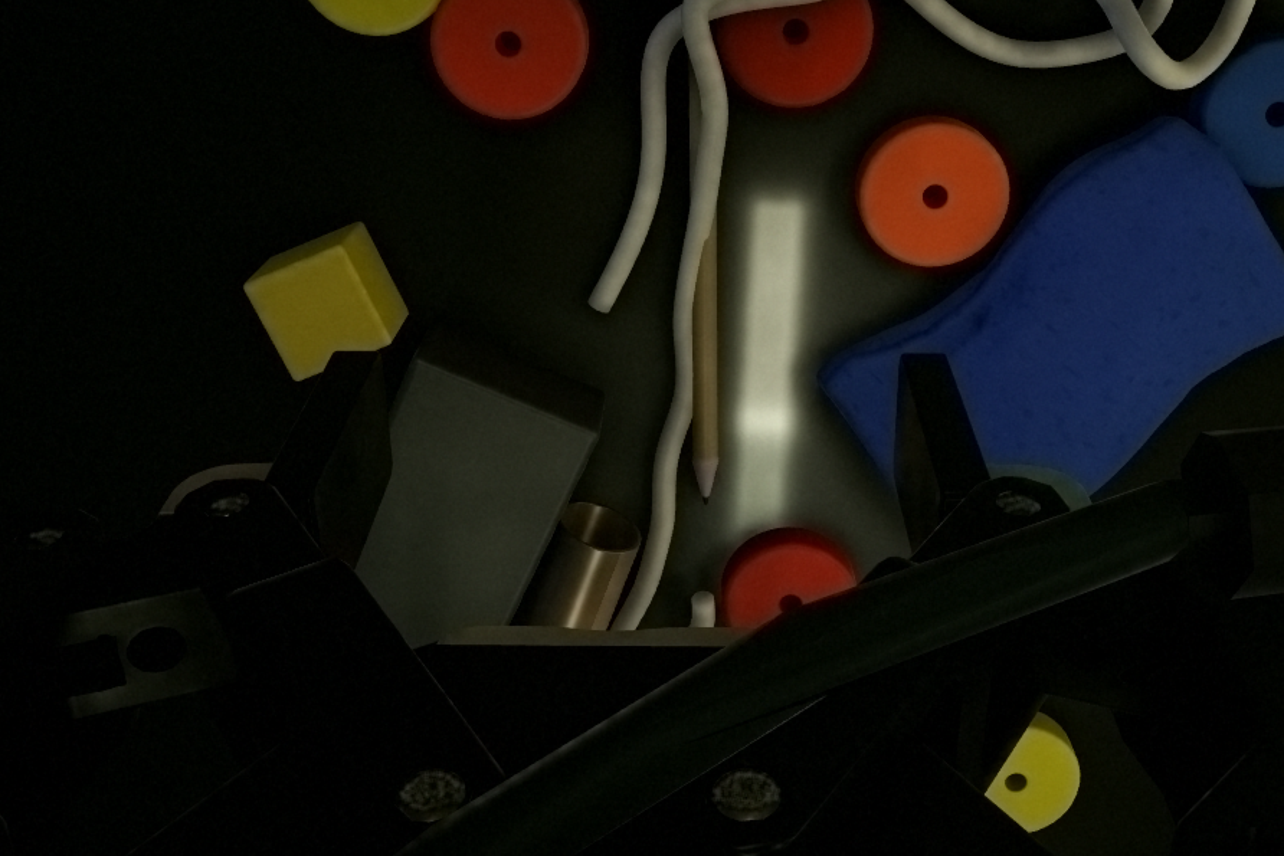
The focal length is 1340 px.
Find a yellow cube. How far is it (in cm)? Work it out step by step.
Position in the image: (320, 276)
Edges: (267, 332), (388, 271)
Span in the image = √((388 - 267)² + (332 - 271)²) = 136 px
Actual span ≈ 3.3 cm
Depth = focal length × actual span / span in the image = 1340 × 3.3 / 136 = 32.5 cm
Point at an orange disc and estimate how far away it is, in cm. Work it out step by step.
Position in the image: (946, 232)
Edges: (863, 225), (1000, 156)
Span in the image = √((1000 - 863)² + (225 - 156)²) = 153 px
Actual span ≈ 3.7 cm
Depth = focal length × actual span / span in the image = 1340 × 3.7 / 153 = 32.4 cm
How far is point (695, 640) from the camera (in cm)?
13.5
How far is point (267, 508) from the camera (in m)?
0.152
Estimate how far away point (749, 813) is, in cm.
10.6
